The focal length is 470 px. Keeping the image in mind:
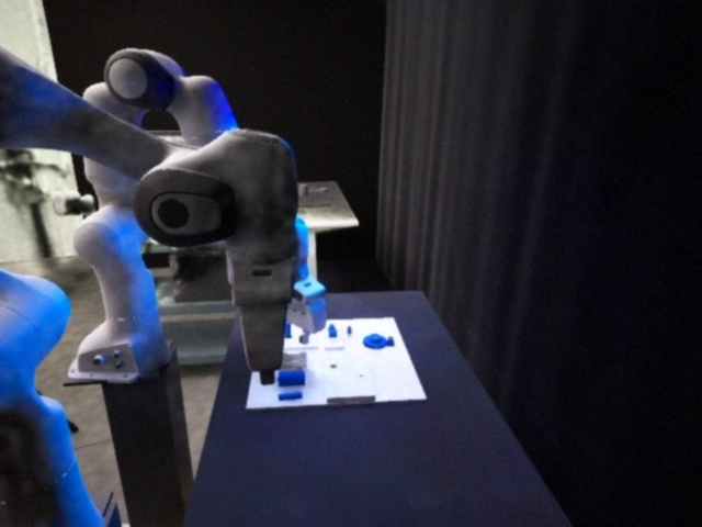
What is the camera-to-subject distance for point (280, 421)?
94.4cm

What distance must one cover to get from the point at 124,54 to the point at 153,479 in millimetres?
991

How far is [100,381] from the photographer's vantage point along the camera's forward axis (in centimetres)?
105.5

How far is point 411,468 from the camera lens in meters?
0.83

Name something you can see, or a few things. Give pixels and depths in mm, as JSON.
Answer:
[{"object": "large blue cylinder", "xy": [298, 377], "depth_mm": 1031}]

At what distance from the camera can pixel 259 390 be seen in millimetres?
1030

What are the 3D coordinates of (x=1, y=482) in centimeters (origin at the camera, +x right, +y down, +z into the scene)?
(-42.7, 26.7, 57.0)

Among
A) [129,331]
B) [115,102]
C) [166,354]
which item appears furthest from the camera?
[166,354]

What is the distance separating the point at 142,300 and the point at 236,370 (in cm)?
26.9

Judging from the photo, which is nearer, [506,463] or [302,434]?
[506,463]

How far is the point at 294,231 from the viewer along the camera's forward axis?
1.822ft

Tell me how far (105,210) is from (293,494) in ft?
2.20

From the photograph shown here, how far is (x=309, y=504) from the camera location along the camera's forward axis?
0.76 metres

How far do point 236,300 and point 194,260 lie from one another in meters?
1.77

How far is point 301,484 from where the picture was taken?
31.21 inches

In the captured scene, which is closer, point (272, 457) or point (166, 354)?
point (272, 457)

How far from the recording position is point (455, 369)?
1.13m

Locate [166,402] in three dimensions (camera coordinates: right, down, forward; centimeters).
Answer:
(-44.2, 33.2, 111.6)
